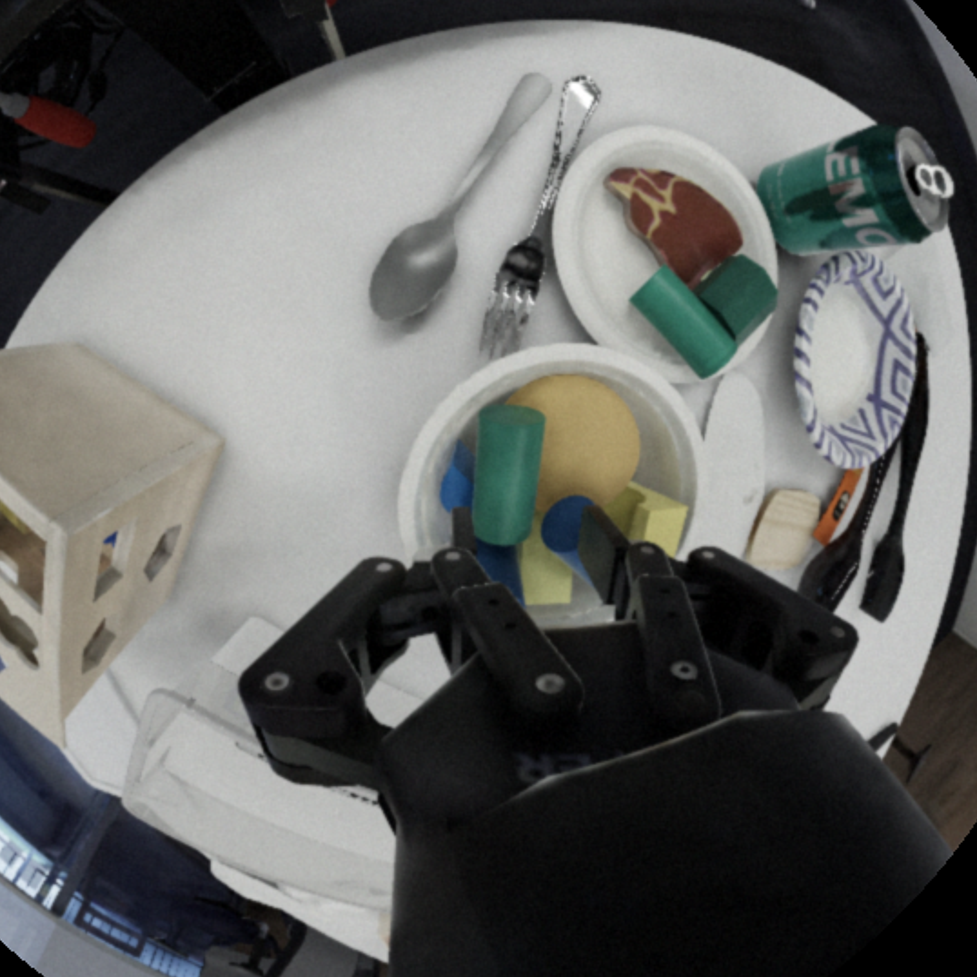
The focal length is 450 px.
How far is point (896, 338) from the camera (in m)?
0.205
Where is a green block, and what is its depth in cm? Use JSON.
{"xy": [750, 304], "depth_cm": 19.0}
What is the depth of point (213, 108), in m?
0.806
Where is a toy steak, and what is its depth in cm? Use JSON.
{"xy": [701, 226], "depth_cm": 20.4}
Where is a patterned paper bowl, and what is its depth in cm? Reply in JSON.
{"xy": [847, 364], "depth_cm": 23.3}
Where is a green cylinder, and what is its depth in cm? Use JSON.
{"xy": [500, 487], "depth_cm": 19.5}
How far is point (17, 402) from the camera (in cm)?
14.8
